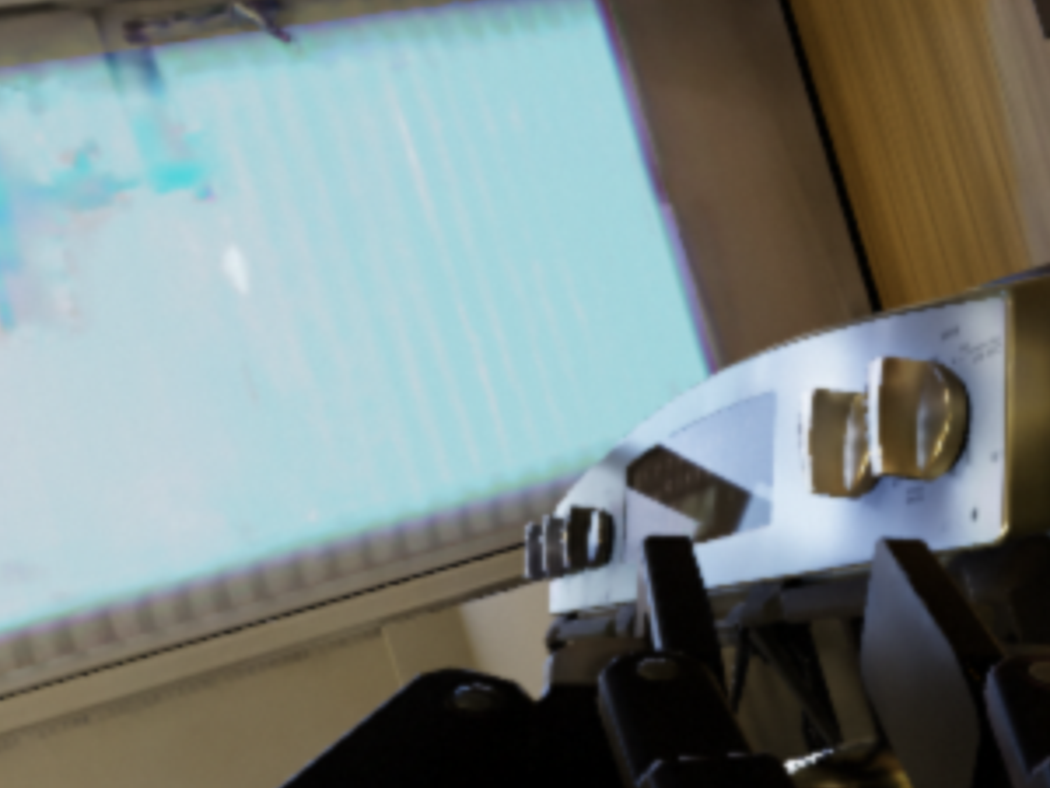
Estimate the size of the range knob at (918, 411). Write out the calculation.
Real span ≈ 5.3 cm
Endpoints: (918, 360), (918, 478)
Apparent span = 478 - 360 = 118 px
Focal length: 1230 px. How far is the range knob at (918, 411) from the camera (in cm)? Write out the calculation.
Depth = focal length * real span / apparent span = 1230 * 5.3 / 118 = 55.2 cm
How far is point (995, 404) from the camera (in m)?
0.52
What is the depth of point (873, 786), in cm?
56.4
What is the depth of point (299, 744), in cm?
181.0
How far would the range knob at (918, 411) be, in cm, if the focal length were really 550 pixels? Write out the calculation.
Depth = focal length * real span / apparent span = 550 * 5.3 / 118 = 24.7 cm
